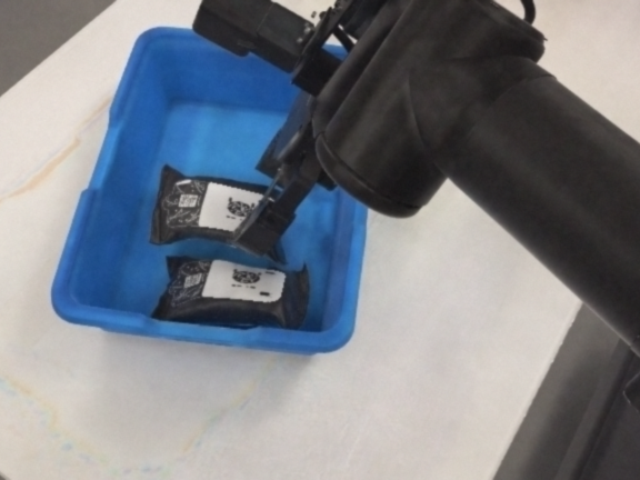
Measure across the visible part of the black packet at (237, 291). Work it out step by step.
Real size: about 12.3 cm
Edge pixels: (165, 287), (309, 296)
Size in pixels = sqrt((309 - 165)^2 + (296 - 287)^2) = 144 px
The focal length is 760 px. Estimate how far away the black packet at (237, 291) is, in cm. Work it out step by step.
Distance from the camera = focal length * real size / size in pixels = 760 * 12.3 / 144 = 64.9 cm
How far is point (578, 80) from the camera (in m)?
0.844
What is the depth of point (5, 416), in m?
0.615
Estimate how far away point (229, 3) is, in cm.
51.2
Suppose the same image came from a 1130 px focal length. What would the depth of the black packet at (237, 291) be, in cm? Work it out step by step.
Distance from the camera = focal length * real size / size in pixels = 1130 * 12.3 / 144 = 96.5 cm
